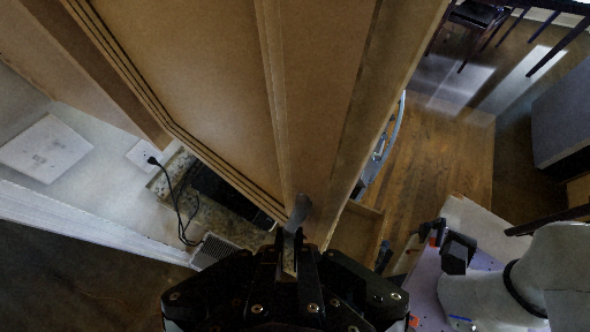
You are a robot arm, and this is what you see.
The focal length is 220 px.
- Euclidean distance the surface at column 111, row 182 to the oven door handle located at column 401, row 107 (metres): 1.289
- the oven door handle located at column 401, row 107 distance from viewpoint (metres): 1.199
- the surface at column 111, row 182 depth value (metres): 0.675
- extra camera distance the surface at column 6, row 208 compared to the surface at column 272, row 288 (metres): 0.354
